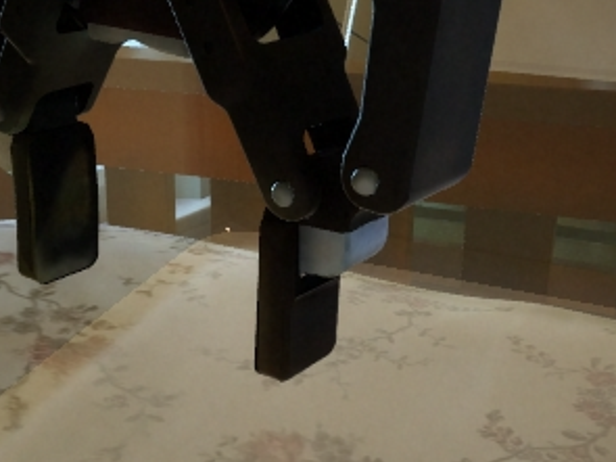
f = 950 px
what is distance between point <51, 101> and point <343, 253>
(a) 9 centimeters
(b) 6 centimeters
(a) 9 centimeters
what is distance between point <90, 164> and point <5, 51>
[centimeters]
4 centimeters.
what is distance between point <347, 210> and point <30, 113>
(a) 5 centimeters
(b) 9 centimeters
(b) 9 centimeters
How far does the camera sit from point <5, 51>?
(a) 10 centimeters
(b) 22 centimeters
(b) 22 centimeters
